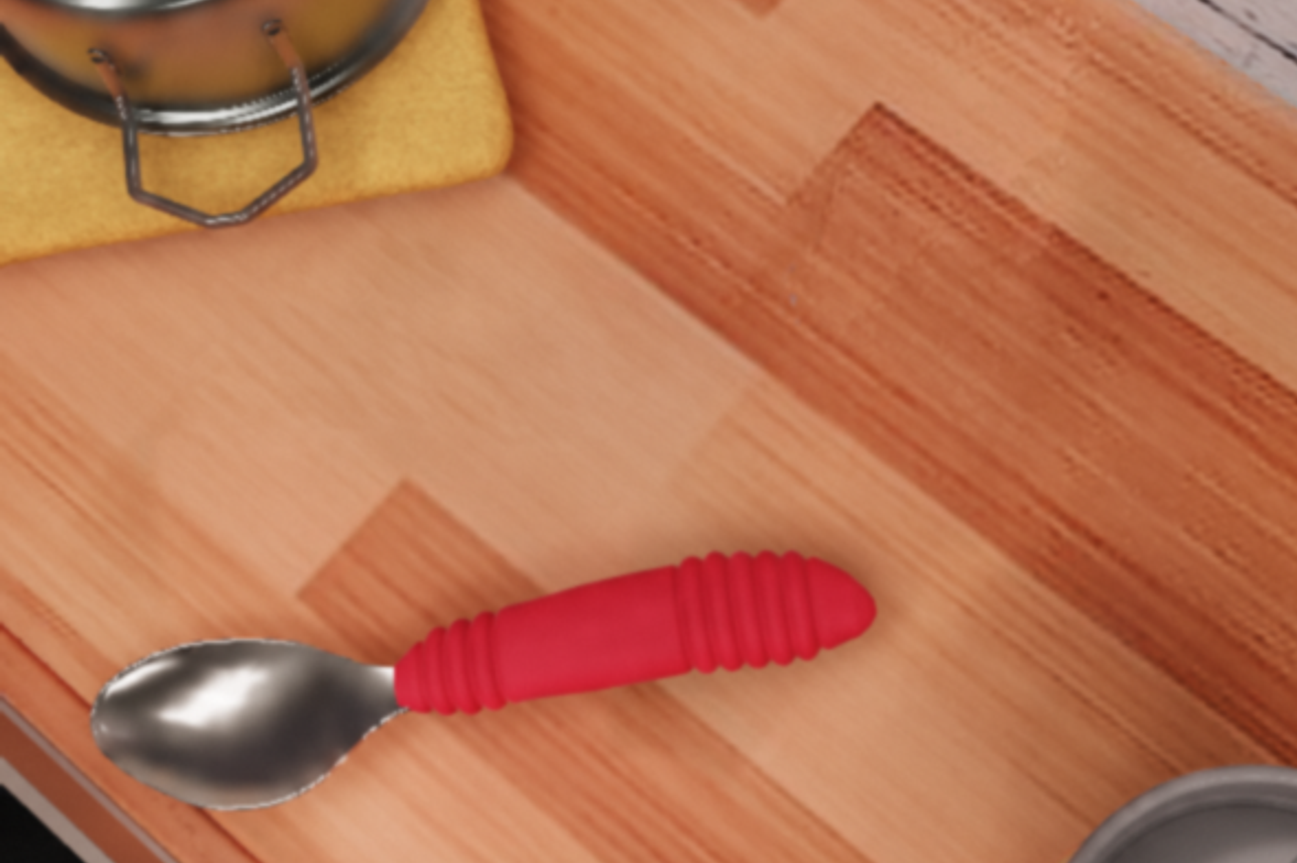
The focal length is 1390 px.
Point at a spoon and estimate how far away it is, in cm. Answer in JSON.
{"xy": [247, 709], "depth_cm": 26.4}
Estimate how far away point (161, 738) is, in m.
0.26
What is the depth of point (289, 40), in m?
0.27
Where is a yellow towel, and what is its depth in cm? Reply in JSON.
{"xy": [443, 117], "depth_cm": 28.3}
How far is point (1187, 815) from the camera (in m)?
0.21
